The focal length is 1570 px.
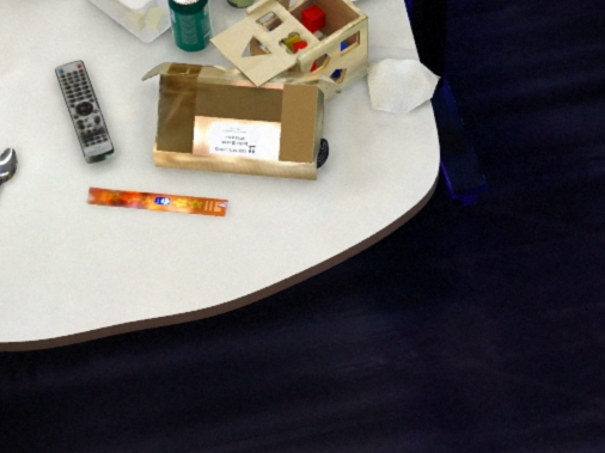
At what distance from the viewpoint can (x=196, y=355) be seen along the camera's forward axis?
3.159 meters

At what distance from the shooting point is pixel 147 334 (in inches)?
125.61

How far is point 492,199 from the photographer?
334.9cm

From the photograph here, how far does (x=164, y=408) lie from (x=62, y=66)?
81.3 cm

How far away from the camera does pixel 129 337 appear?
3.187m

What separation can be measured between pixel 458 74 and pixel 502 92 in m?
0.109

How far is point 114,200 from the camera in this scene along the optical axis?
2.455 meters

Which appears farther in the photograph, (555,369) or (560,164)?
(560,164)

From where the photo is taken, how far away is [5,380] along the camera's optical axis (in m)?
3.140

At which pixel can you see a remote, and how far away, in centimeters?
(96, 140), 249.9 centimeters

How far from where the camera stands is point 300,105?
242.1 centimetres

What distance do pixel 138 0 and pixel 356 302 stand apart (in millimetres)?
939

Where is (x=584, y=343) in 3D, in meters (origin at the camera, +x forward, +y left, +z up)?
(3.148, -0.559, -0.233)

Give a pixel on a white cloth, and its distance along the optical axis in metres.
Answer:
[407,90], 2.551 metres

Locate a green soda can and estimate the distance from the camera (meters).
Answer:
(185,19), 2.544 meters

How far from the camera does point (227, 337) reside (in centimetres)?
318.0

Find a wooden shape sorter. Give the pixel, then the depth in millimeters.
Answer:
[267, 43], 2457 millimeters

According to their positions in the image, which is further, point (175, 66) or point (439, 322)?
point (439, 322)

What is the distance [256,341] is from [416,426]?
36.8 centimetres

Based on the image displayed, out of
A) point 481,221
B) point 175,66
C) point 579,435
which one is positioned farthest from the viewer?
point 481,221

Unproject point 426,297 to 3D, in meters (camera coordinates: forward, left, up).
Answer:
(3.219, -0.252, -0.144)
